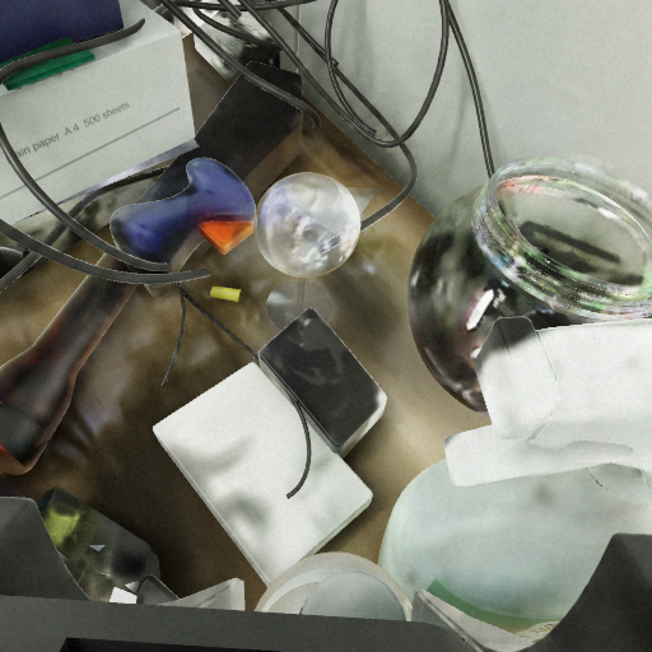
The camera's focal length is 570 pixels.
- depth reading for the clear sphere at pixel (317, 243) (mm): 345
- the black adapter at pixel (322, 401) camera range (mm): 358
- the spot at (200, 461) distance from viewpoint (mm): 347
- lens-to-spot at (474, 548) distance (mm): 226
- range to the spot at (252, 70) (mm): 562
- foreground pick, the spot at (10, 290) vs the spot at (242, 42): spot at (10, 290)
